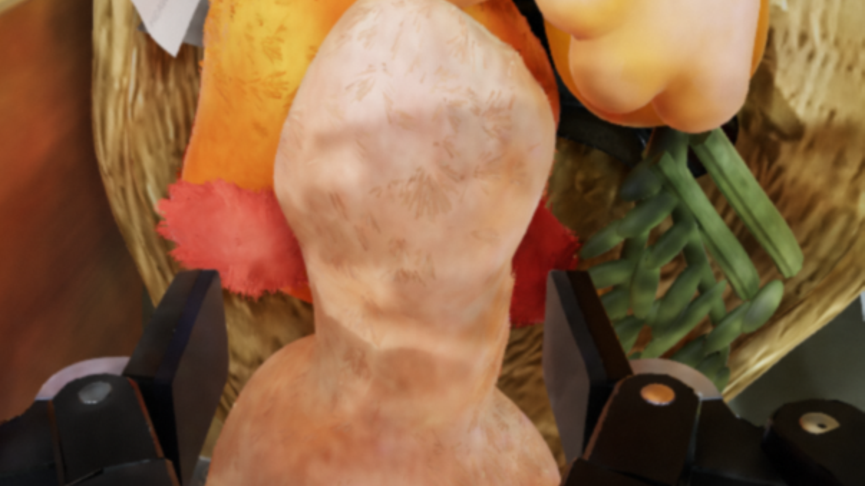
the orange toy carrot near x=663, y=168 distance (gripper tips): 62mm.
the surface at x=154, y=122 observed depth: 214mm.
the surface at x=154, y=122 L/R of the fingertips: Left.
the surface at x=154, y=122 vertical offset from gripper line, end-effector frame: Up 20mm.
